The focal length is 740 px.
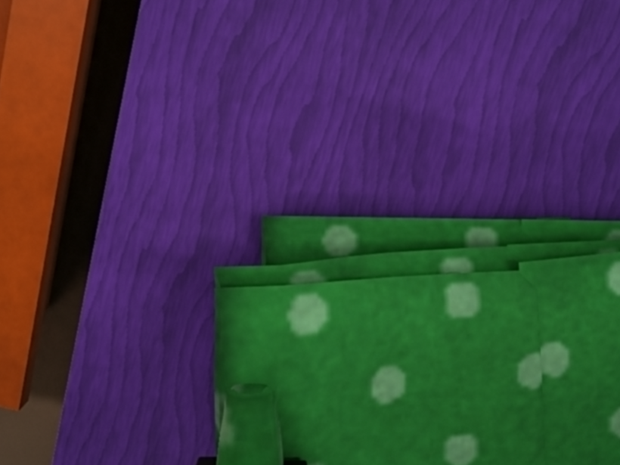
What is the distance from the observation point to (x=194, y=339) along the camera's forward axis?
202 mm

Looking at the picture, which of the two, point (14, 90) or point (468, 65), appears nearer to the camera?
point (468, 65)

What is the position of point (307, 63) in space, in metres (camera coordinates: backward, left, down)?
(-0.188, 0.001, -0.043)

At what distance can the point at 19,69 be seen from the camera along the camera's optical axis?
8.60 inches

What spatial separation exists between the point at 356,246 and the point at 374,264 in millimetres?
19

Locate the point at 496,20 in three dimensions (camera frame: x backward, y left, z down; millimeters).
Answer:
(-186, -47, -54)

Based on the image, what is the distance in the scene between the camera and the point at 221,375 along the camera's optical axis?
0.156 m

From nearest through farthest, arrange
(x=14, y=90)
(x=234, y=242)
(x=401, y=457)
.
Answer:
(x=401, y=457) < (x=234, y=242) < (x=14, y=90)

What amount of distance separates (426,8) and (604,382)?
102mm

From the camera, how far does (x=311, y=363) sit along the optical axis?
160mm

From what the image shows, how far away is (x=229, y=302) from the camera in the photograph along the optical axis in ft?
0.521

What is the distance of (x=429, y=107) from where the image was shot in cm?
19.0

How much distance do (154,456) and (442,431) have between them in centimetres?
8.4

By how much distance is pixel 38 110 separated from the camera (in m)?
0.220

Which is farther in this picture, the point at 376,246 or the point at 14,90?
the point at 14,90

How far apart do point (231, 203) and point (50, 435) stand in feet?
0.539

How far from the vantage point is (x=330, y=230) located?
0.188m

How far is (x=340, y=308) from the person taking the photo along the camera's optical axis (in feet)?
0.535

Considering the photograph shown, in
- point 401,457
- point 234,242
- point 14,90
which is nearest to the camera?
point 401,457

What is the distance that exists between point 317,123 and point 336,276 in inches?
1.78

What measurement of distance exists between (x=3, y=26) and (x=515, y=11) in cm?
18.5

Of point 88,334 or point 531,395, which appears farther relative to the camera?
point 88,334

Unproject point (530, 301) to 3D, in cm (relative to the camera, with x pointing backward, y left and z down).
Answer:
(-17.3, -5.1, 1.6)
